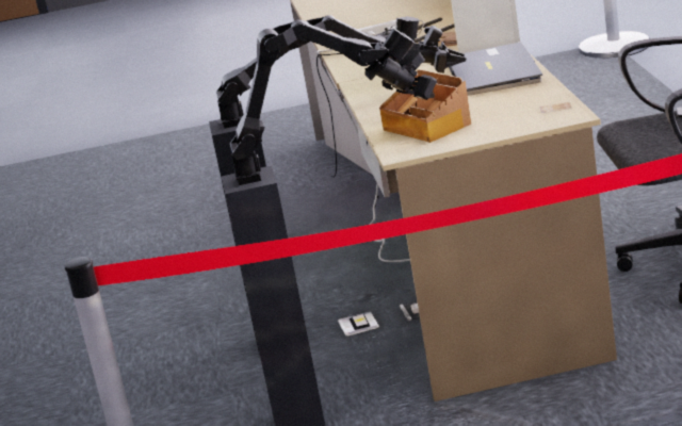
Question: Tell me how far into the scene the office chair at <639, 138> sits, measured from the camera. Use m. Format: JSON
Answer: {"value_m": 4.48}

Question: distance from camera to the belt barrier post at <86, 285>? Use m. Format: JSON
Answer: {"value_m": 3.21}

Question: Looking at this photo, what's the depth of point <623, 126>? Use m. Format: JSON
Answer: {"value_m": 4.59}

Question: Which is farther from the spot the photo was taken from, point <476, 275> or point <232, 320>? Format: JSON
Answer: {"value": "point <232, 320>"}

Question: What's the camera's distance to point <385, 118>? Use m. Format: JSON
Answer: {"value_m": 4.07}

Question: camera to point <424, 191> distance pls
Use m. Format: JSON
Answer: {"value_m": 3.89}

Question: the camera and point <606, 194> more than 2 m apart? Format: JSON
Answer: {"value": true}

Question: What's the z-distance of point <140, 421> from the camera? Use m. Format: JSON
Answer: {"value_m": 4.31}

